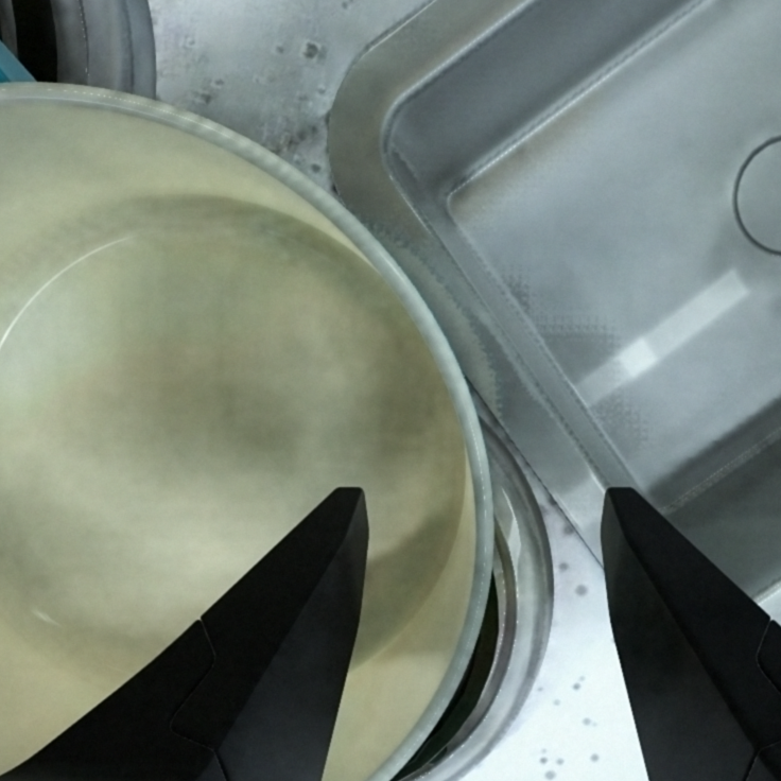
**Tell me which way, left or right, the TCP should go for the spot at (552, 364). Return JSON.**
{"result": "right"}

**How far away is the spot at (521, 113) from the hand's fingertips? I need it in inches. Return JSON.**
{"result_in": 6.2}

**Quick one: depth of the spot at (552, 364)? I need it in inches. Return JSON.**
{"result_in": 9.5}

